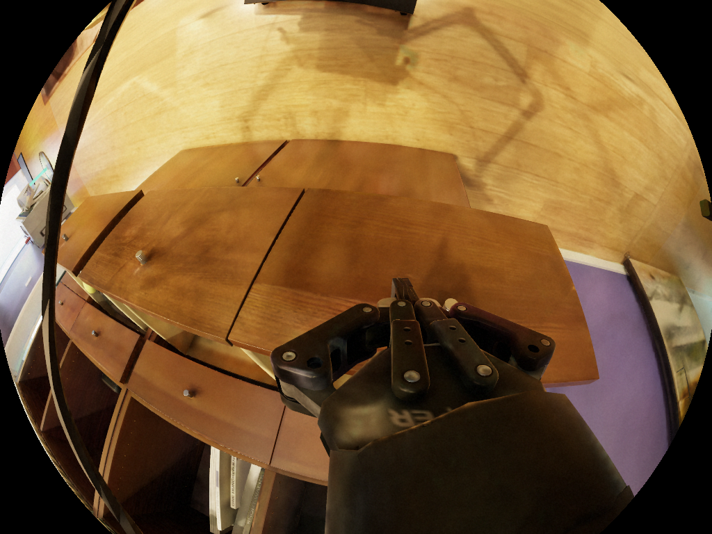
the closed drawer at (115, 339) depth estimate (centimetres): 37.5
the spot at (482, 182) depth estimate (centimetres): 99.0
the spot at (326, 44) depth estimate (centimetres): 65.8
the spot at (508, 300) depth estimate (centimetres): 20.4
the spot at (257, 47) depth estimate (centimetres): 66.7
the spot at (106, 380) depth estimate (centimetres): 44.9
